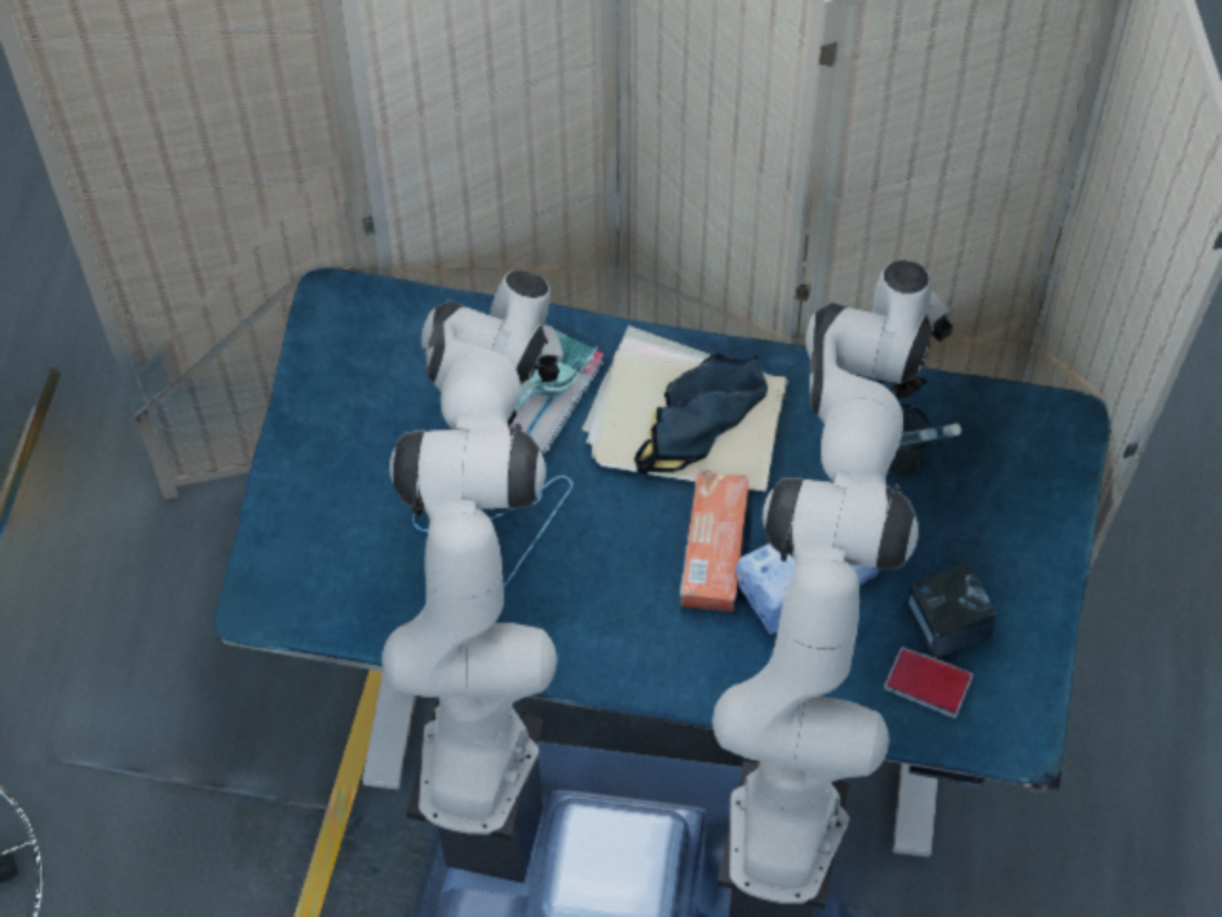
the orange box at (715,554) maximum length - 23 centimetres
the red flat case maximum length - 12 centimetres
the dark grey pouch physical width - 12 centimetres
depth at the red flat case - 429 centimetres
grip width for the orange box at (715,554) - 9 centimetres
